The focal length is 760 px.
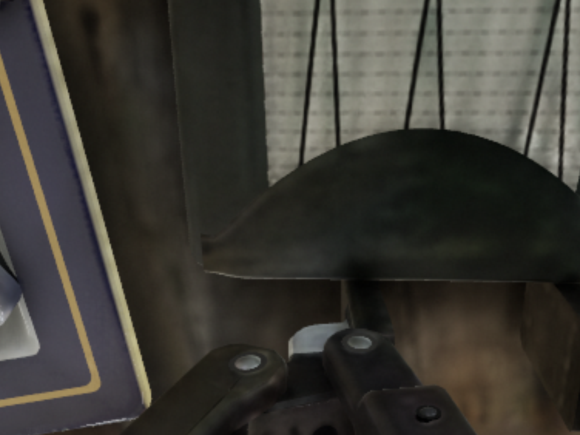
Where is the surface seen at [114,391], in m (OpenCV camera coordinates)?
(-0.035, 0.034, 0.147)

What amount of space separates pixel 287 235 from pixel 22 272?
0.05 meters

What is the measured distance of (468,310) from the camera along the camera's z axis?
6.80 inches

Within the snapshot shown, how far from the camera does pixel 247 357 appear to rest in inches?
4.65

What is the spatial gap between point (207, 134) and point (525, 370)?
95 millimetres

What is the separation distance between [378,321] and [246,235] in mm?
32

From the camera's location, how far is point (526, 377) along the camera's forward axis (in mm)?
179

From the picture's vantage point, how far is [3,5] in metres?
0.12

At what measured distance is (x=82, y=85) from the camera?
0.15 m

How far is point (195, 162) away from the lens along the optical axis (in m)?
0.14

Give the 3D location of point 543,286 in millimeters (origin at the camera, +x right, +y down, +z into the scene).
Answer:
(53, 14, 156)

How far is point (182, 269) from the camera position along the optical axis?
6.60 inches

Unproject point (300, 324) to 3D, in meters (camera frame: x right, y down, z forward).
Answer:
(0.002, 0.025, 0.173)

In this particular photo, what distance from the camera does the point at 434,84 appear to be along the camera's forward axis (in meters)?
0.13

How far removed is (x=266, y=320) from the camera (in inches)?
6.77
